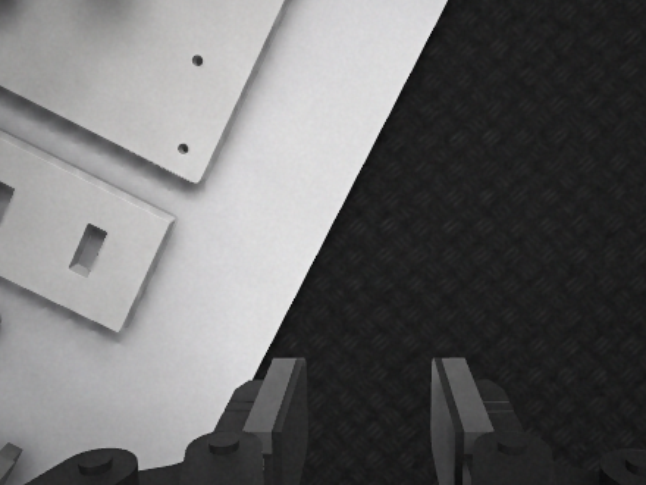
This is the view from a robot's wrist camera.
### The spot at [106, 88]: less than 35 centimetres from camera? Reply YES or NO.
YES

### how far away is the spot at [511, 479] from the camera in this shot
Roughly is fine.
10 centimetres

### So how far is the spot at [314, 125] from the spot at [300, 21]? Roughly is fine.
4 centimetres

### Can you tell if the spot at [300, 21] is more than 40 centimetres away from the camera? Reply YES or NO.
NO

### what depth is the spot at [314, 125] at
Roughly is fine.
26 centimetres

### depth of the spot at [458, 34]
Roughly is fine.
25 centimetres

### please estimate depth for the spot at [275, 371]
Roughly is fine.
14 centimetres

